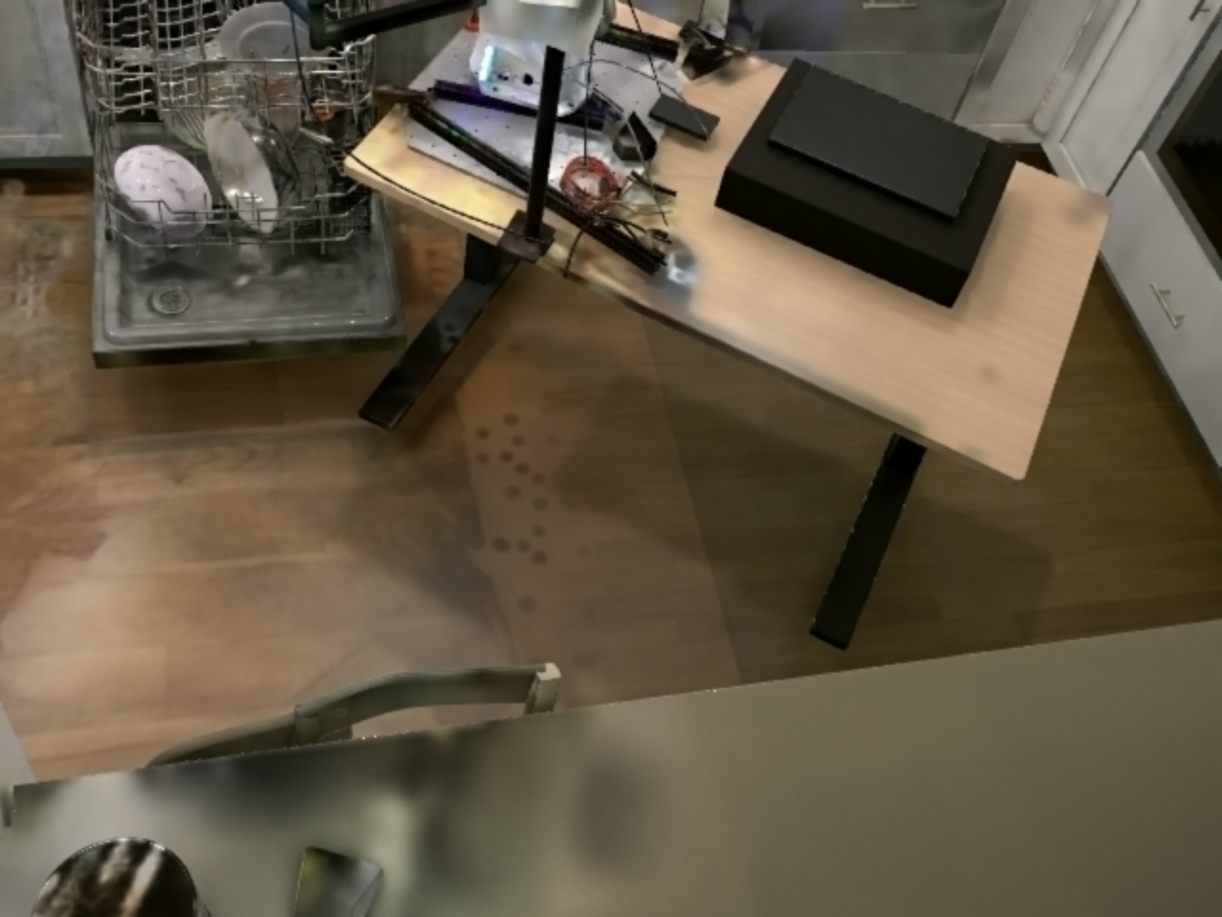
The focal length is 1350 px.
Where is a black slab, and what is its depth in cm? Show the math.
Position in the image: (862, 142)
Opposite edges: (788, 104), (969, 181)
Apparent size = √((969 − 788)² + (181 − 104)²) = 197 px
Physical size ≈ 33.8 cm
Depth = focal length × physical size ÷ apparent size = 1350 × 33.8 ÷ 197 = 231.6 cm
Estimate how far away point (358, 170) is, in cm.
223.4
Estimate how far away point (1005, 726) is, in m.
1.589
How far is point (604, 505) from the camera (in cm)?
280.1
